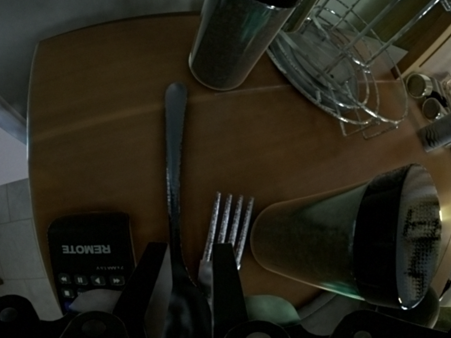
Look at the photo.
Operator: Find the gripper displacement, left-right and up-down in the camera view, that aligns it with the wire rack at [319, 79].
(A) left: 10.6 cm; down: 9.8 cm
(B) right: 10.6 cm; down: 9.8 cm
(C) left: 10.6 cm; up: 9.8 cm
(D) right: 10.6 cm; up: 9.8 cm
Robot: D
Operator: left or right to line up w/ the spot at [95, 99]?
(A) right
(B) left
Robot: B
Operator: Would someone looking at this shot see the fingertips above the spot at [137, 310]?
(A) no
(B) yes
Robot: B
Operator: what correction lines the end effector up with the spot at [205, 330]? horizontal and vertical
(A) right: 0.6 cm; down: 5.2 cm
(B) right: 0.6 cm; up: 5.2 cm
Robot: A
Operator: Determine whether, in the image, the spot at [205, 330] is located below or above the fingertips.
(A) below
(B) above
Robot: A
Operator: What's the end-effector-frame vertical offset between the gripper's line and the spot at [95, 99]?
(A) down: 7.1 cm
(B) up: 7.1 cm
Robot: B
